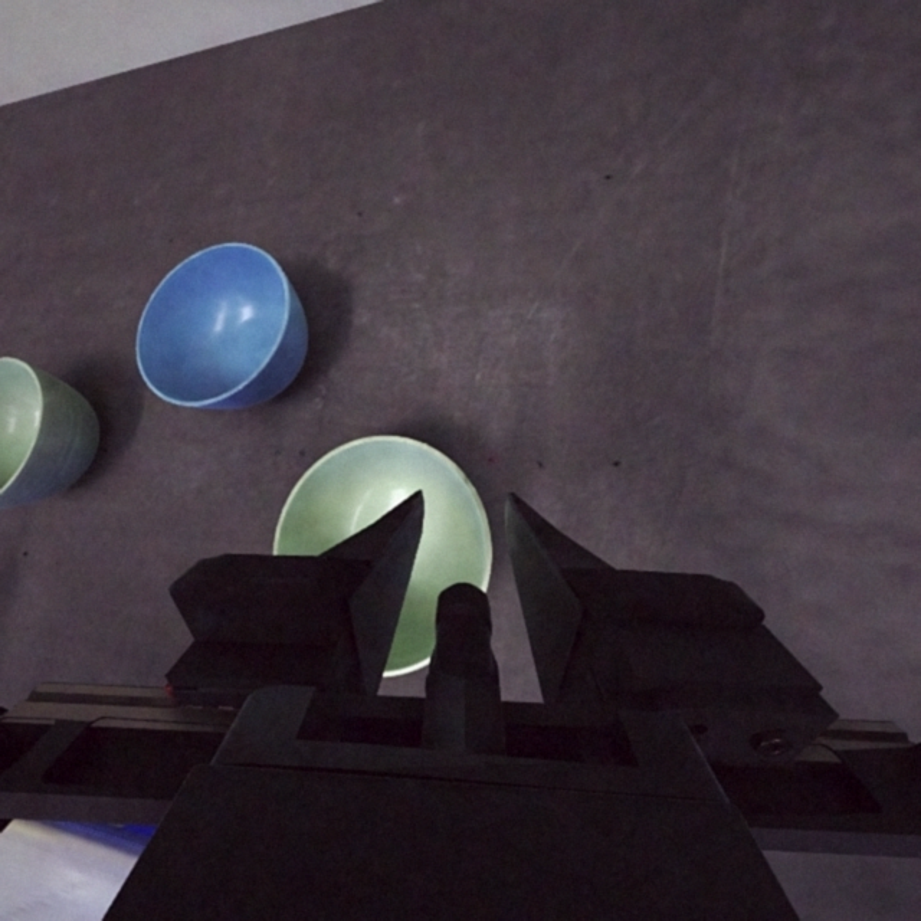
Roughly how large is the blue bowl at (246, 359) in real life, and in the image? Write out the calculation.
Actual span ≈ 13.5 cm
Edges: (138, 325), (307, 325)
Span in the image = 307 - 138 = 169 px
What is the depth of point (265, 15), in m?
0.361
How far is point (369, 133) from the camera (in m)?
0.313
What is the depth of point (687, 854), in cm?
2.7
